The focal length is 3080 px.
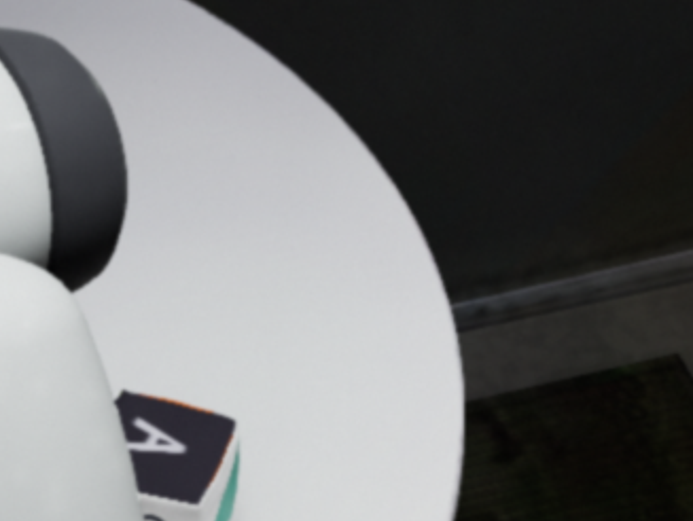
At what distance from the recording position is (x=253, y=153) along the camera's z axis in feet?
6.82

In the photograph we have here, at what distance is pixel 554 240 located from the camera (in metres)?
3.05

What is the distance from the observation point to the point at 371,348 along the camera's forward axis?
1.95 meters

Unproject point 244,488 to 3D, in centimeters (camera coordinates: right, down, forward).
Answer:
(-6.1, 13.7, 185.2)

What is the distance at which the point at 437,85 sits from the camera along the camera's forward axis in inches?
112.09

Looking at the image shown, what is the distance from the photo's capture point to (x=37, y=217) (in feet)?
3.47

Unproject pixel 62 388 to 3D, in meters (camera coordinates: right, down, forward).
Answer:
(-0.090, 0.041, 0.976)

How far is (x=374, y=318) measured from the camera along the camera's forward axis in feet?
6.46

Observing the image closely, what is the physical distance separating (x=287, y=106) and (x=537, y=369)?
972 mm

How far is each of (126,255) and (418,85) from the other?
88.1cm

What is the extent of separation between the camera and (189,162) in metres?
2.07

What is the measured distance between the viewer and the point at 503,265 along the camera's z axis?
10.006ft

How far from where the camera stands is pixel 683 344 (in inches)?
121.29

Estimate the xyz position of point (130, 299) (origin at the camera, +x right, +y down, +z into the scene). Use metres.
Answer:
(-0.138, 0.025, 1.966)
